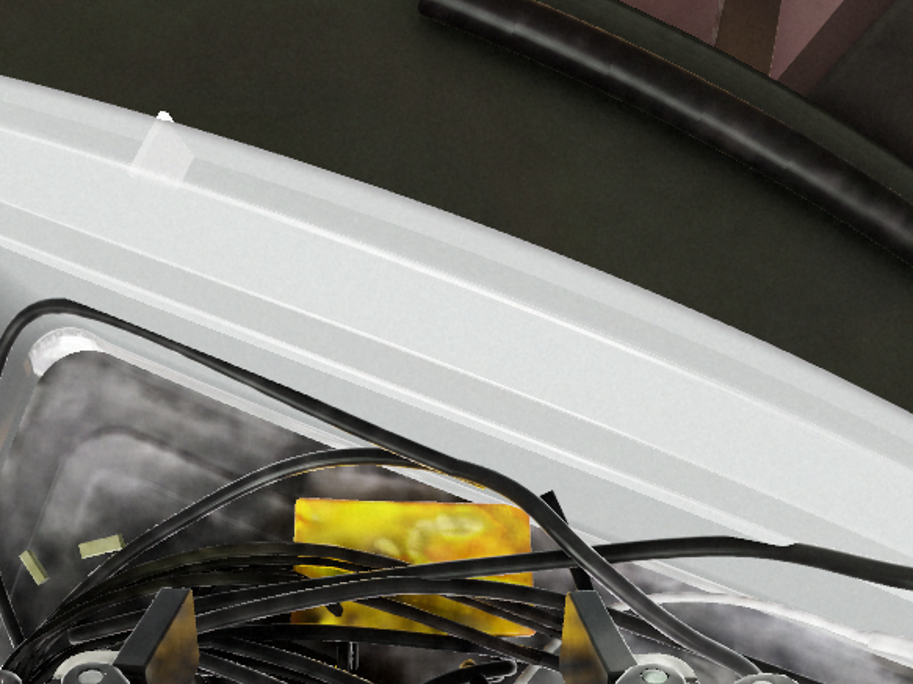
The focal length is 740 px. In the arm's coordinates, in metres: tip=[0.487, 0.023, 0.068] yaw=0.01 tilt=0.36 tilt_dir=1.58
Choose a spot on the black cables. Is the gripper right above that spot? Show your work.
Black cables: pixel (309, 681)
Going straight down, the gripper lands at: (376, 588)
Gap right in the image ≈ -0.020 m
Gap up in the image ≈ -0.030 m
Image right, in the arm's axes = (cos(yaw), sin(yaw)) = (cos(0.01), sin(0.01)) = (1.000, 0.010)
Image up, in the arm's axes = (-sin(yaw), cos(yaw)) = (-0.010, 1.000)
Move = gap right * image right + gap up * image up = -0.020 * (1.000, 0.010) + (-0.030) * (-0.010, 1.000) = (-0.020, -0.030) m
Target = tip + move = (0.487, 0.023) + (-0.020, -0.030) = (0.467, -0.007) m
Distance to move = sqrt((-0.020)^2 + (-0.030)^2) = 0.036 m
Lined up (within 0.02 m)? 0.036 >= 0.02, so no
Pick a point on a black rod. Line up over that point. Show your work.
Black rod: pixel (862, 210)
Going straight down, the gripper lands at: (376, 588)
Gap right in the image ≈ 0.202 m
Gap up in the image ≈ 0.136 m
Image right, in the arm's axes = (cos(yaw), sin(yaw)) = (cos(0.01), sin(0.01)) = (1.000, 0.010)
Image up, in the arm's axes = (-sin(yaw), cos(yaw)) = (-0.010, 1.000)
Move = gap right * image right + gap up * image up = 0.202 * (1.000, 0.010) + 0.136 * (-0.010, 1.000) = (0.201, 0.138) m
Target = tip + move = (0.487, 0.023) + (0.201, 0.138) = (0.688, 0.161) m
Distance to move = sqrt(0.201^2 + 0.138^2) = 0.244 m
Lined up already (within 0.02 m)? 0.244 >= 0.02, so no
